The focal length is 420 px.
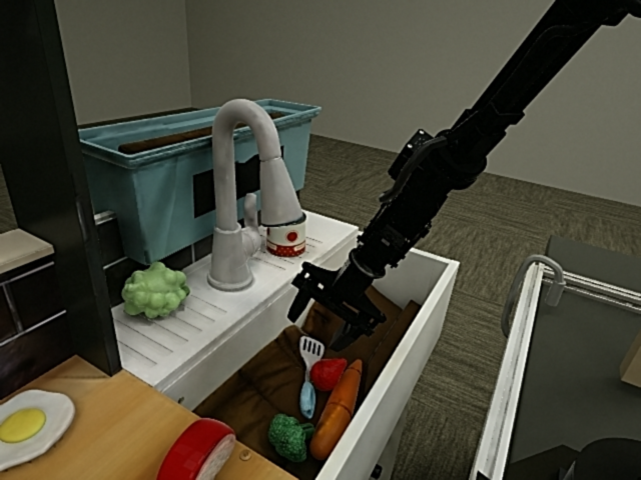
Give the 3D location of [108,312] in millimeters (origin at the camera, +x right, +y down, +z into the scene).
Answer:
(-162, 56, 319)

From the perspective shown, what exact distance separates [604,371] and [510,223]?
1.81 metres

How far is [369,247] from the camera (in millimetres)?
387

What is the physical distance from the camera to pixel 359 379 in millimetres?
486

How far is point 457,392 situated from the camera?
3.581 ft

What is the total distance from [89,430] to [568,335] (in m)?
0.50

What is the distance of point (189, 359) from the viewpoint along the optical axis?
1.200 ft

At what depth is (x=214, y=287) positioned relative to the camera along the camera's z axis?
1.503ft

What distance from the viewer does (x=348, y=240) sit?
1.990ft

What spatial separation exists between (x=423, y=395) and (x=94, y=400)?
3.002 feet

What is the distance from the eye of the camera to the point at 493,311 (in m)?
1.43

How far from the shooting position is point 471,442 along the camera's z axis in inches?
37.83

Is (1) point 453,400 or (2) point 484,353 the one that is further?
(2) point 484,353

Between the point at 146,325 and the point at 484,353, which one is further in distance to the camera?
the point at 484,353

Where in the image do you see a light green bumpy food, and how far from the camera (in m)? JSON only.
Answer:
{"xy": [157, 286], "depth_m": 0.396}

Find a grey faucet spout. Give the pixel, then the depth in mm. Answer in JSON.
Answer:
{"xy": [284, 203], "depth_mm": 371}

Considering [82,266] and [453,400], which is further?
[453,400]

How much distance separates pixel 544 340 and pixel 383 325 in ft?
0.68

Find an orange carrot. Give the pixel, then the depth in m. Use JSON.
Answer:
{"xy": [323, 447], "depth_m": 0.399}

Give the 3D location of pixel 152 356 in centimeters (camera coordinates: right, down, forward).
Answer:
(-14.6, 10.2, 36.3)

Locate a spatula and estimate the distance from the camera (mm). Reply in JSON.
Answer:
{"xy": [307, 411], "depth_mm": 448}

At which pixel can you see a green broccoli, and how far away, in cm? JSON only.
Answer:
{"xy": [291, 434], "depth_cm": 39.5}
